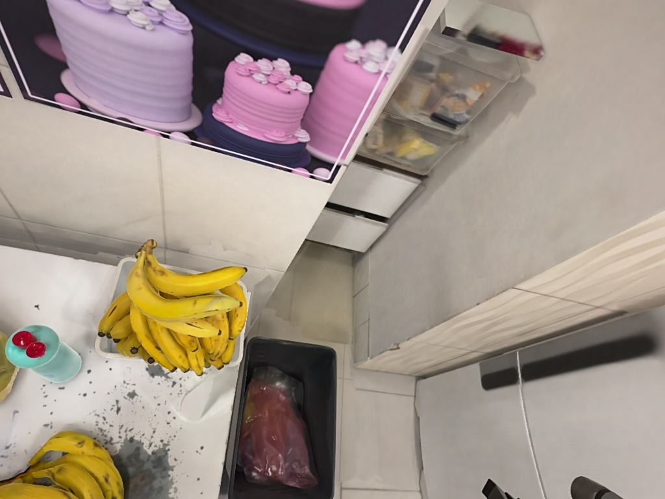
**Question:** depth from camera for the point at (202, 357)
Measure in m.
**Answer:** The camera is 0.681m from the point at (202, 357).

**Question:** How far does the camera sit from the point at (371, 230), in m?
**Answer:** It's 1.816m away.

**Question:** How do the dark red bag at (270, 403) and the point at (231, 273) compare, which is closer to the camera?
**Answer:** I'd say the point at (231, 273).

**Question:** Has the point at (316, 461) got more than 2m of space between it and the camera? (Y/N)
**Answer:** N

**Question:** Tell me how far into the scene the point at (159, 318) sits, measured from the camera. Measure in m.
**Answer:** Roughly 0.560m from the viewpoint.

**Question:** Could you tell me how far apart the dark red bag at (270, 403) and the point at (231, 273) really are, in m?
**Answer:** Roughly 0.756m in a straight line.

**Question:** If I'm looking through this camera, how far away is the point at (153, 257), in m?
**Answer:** 0.629m from the camera.

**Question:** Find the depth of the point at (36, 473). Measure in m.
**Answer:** Maybe 0.604m.

